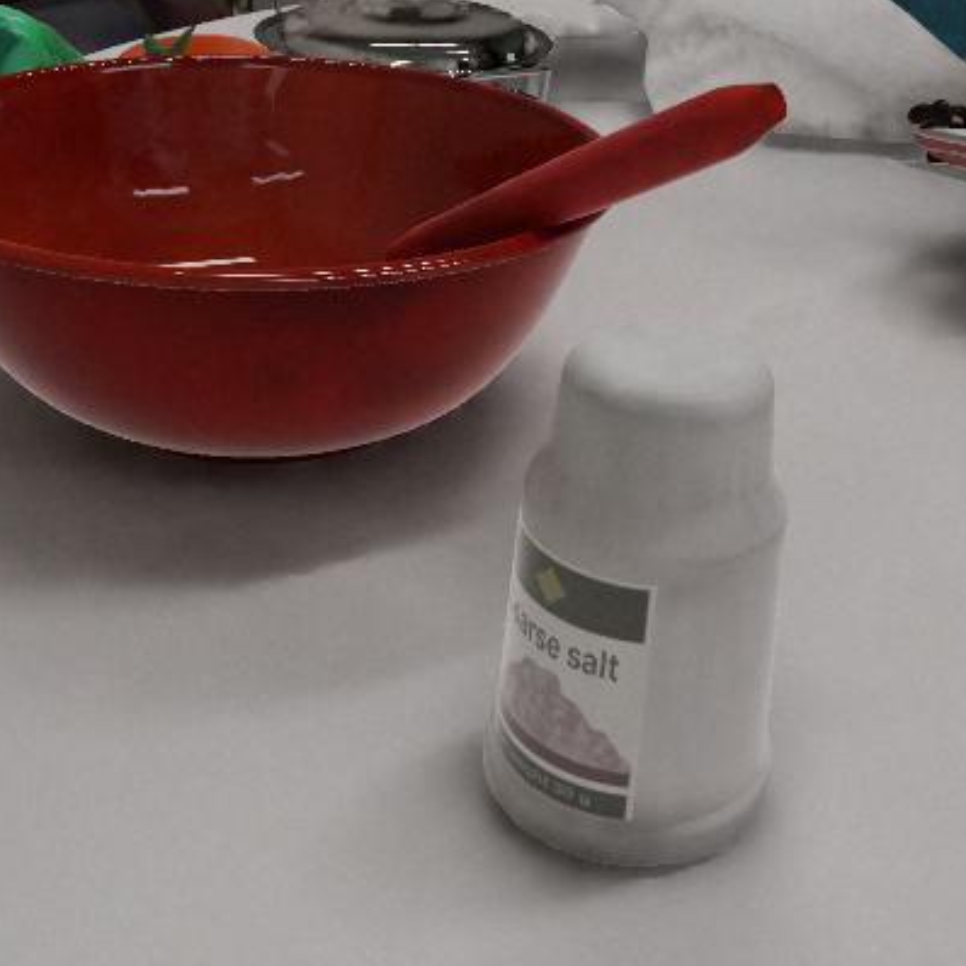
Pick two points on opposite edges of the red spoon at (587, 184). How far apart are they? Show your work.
Real span ≈ 1.2 cm
Edges: (573, 150), (599, 210)
Span in pixels = √((599 − 573)² + (210 − 150)²) = 65 px
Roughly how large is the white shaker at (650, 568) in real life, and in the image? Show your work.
Real span ≈ 7.8 cm
Edges: (614, 863), (681, 322)
Span in pixels = √((681 − 614)² + (863 − 322)²) = 545 px
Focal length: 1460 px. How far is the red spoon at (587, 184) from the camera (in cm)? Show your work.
Distance = focal length × real span / span in pixels = 1460 × 1.2 / 65 = 27.0 cm
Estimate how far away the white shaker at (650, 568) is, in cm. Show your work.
Distance = focal length × real span / span in pixels = 1460 × 7.8 / 545 = 20.9 cm
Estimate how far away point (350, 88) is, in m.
0.38
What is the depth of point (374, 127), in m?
0.38
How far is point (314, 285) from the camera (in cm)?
25.0
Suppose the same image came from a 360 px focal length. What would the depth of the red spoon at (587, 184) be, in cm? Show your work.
Distance = focal length × real span / span in pixels = 360 × 1.2 / 65 = 6.6 cm
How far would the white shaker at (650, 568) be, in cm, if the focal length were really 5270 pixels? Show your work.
Distance = focal length × real span / span in pixels = 5270 × 7.8 / 545 = 75.4 cm
